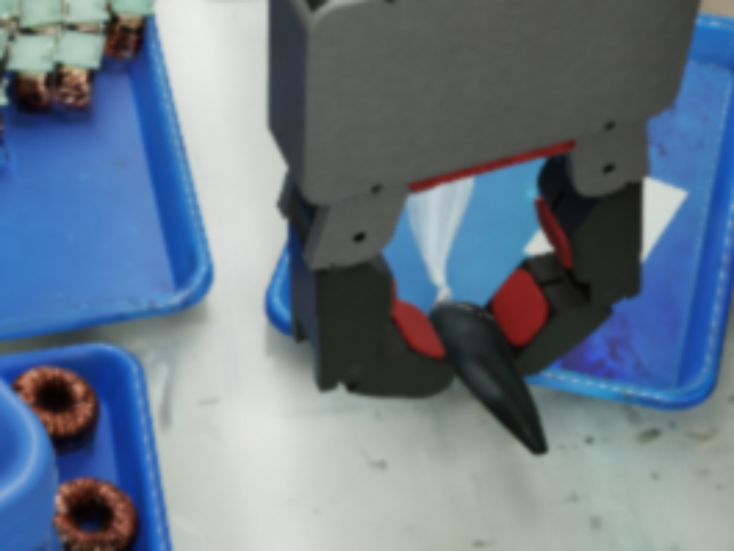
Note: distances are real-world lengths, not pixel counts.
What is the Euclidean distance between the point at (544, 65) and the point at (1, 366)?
383 millimeters
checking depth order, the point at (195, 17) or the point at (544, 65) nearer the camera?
The point at (544, 65)
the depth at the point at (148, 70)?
1221 millimeters
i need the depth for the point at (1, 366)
1048 millimeters
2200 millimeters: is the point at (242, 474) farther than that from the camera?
No
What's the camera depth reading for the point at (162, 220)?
1158 millimeters
